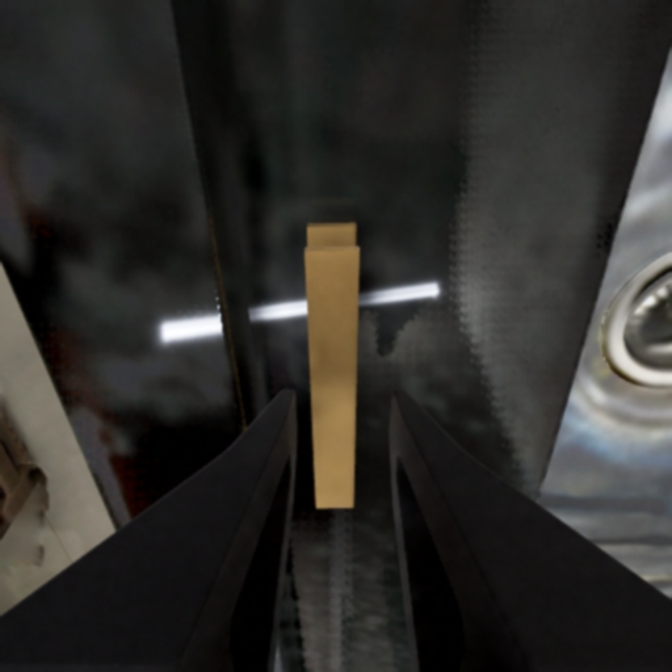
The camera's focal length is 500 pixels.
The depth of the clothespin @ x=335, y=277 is 9.8 centimeters.
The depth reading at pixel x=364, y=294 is 11.8 centimeters.
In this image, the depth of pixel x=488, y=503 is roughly 6.5 centimeters.
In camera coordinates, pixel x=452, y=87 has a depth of 9.4 centimeters.
